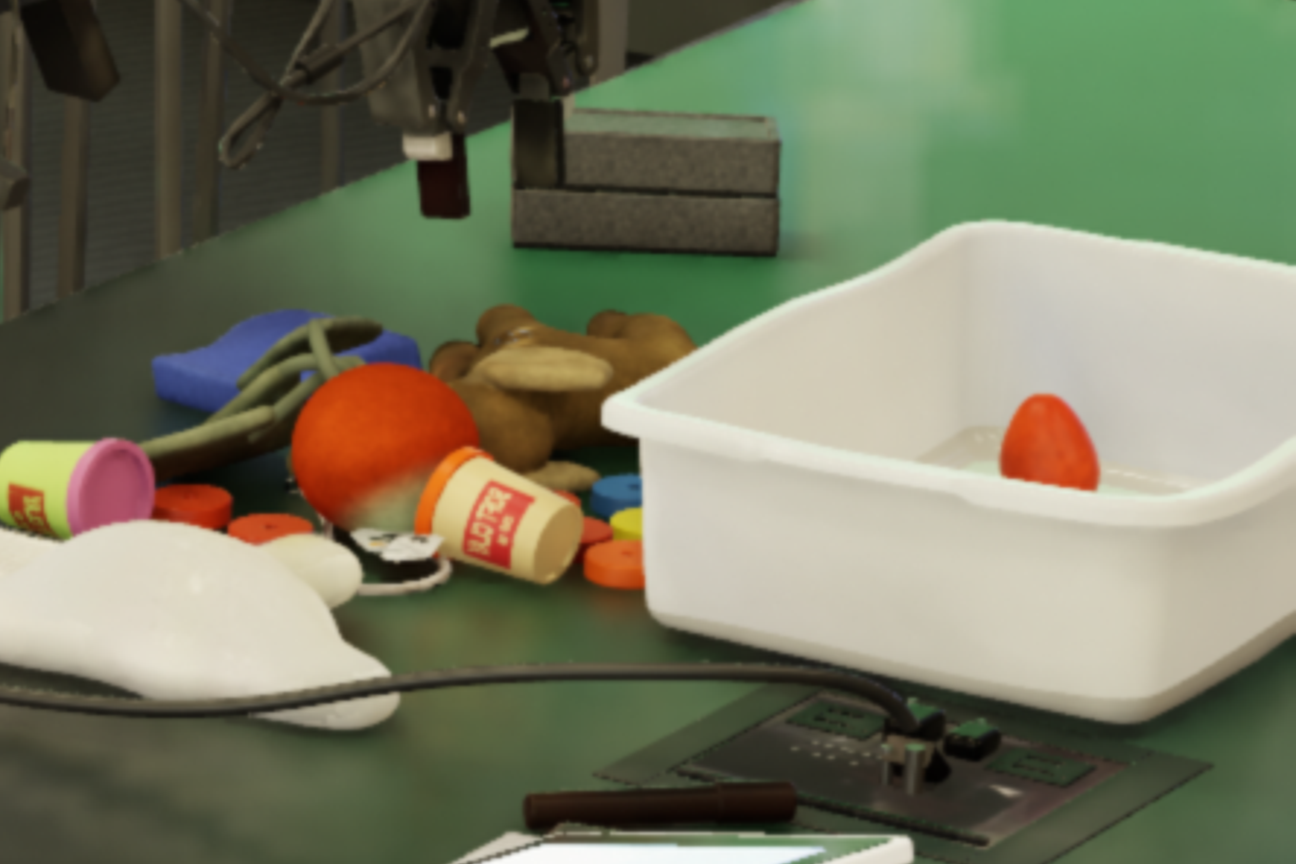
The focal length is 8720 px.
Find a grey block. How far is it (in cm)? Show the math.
Pixel: (547, 226)
Edge pixels: (511, 217), (778, 225)
Span in the image = sqrt((778 - 511)^2 + (225 - 217)^2) = 267 px
Physical span: about 12.6 cm
Distance from the camera = focal length * physical span / span in the image = 8720 * 12.6 / 267 = 411.5 cm
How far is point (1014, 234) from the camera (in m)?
3.80
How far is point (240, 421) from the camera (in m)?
3.70
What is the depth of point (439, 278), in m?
4.06
